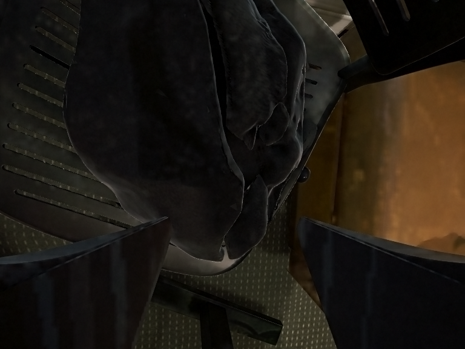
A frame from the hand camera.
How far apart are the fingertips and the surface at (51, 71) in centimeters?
33.0 cm.

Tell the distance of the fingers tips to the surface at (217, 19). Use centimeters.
17.4 cm.

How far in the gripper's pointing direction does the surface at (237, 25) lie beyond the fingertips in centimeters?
14.4 cm.

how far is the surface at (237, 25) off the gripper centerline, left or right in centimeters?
0.3 cm right.

